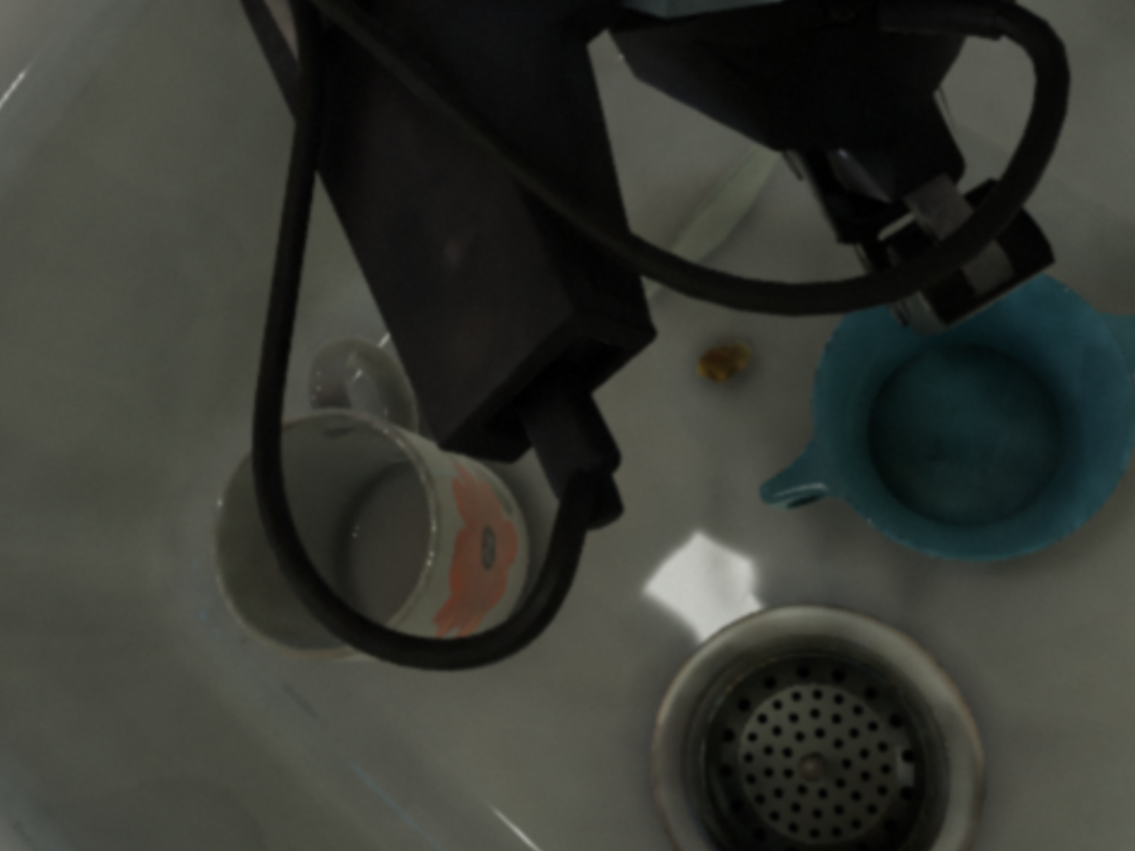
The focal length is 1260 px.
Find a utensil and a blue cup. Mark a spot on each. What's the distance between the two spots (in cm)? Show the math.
Utensil: pixel (722, 219), depth ~ 49.6 cm
Blue cup: pixel (931, 417), depth ~ 44.5 cm
Offset across the image ~ 10.1 cm
Depth offset = 49.6 - 44.5 = 5.1 cm
Distance = sqrt(offset across the image**2 + depth offset**2) = sqrt(10.1**2 + 5.1**2) = 11.3 cm
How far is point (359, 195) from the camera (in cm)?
23.1
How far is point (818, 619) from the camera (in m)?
0.460
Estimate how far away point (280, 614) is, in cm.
44.1
